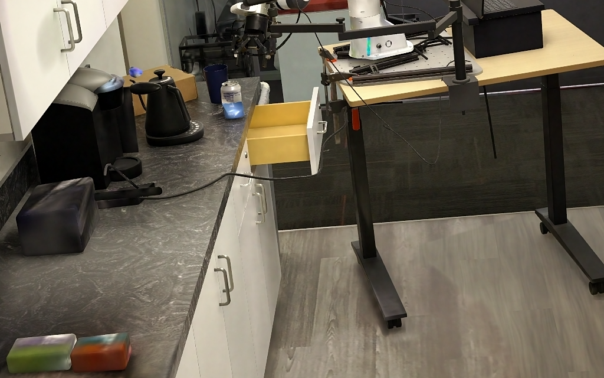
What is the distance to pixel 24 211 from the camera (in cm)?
340.9

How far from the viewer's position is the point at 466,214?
18.233 feet

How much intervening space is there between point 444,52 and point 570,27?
49.2 cm

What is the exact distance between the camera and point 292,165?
6.32 meters

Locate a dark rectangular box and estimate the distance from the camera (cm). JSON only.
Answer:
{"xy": [54, 231], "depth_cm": 339.9}

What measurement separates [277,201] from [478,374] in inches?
71.18

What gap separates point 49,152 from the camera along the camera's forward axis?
3.81 meters

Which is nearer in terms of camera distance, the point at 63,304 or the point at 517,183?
the point at 63,304

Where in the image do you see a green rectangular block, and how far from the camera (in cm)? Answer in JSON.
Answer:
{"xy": [44, 357], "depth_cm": 283.0}

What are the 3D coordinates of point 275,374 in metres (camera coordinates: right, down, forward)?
(-0.089, 0.624, 4.479)

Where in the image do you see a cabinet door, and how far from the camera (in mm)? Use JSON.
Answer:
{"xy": [248, 222], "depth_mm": 4217}

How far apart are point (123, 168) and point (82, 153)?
138 mm

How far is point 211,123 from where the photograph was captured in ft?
14.10

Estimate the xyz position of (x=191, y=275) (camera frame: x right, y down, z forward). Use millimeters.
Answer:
(-267, 210, 3222)

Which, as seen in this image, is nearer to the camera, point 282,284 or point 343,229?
point 282,284

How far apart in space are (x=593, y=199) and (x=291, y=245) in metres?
1.28

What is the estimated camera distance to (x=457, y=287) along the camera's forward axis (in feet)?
16.19

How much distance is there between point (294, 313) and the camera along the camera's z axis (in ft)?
16.02

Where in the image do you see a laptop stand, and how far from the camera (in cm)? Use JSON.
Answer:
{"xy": [495, 31], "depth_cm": 453.2}

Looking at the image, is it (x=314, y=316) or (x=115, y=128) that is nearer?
(x=115, y=128)

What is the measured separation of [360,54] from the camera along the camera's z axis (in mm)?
4558
